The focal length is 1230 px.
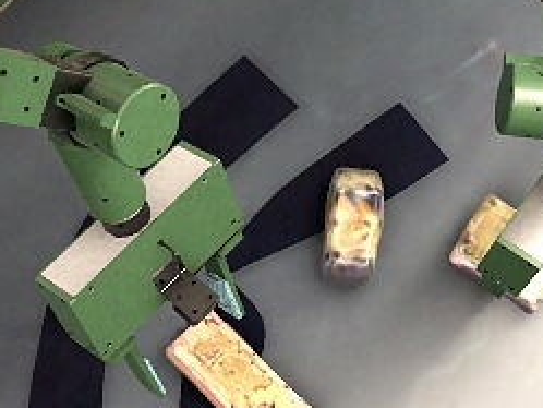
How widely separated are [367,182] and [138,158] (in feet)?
1.620

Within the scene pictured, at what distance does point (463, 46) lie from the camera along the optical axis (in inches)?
51.34

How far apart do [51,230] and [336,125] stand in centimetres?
30.7

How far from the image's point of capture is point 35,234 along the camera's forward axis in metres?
1.179

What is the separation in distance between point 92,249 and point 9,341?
1.022 feet

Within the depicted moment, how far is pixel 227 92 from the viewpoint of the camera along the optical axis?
1.256 metres

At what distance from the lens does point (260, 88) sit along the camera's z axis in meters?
1.261

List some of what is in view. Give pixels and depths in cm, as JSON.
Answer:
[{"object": "pinkish rectangular block", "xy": [221, 369], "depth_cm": 110.8}, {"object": "mottled rounded block", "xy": [350, 252], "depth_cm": 115.6}]

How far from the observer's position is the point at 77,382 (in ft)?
3.674

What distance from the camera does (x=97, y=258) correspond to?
33.66 inches

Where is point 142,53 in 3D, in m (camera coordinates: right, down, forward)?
(-0.133, -0.156, 1.271)

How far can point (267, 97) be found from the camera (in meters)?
1.257

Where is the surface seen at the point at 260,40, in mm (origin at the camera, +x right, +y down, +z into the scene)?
(-12, -170, 1288)

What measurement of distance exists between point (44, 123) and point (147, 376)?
290mm

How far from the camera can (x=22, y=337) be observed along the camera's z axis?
113.6 centimetres
